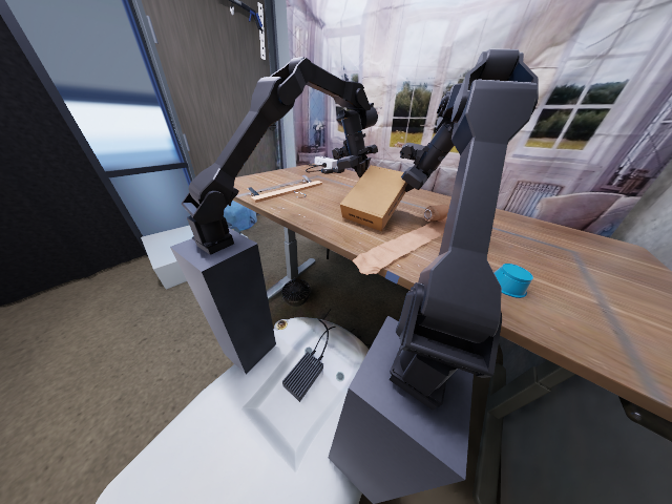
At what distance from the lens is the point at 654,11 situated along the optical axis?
522mm

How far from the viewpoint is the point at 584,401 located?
2.040ft

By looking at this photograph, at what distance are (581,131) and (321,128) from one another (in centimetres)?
113.4

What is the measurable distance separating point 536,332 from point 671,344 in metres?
0.25

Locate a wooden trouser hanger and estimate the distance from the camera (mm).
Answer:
(311, 184), 884 mm

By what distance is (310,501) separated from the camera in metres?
0.48

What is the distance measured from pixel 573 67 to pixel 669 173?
51.3cm

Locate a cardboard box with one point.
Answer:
(371, 190)

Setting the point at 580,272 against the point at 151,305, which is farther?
the point at 151,305

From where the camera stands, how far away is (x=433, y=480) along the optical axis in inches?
9.42

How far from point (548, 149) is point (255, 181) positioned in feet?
3.86

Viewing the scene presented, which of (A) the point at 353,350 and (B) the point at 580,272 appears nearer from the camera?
(B) the point at 580,272

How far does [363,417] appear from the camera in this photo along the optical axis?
10.70 inches

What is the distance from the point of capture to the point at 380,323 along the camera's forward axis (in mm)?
1327

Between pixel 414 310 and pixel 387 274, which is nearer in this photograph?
pixel 414 310

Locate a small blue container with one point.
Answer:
(518, 286)

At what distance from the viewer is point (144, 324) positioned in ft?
3.89

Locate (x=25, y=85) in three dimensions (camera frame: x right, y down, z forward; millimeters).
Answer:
(-1574, -844, 987)

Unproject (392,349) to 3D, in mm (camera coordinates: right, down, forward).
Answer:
(88, 152, 304)

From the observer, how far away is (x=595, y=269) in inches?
20.87
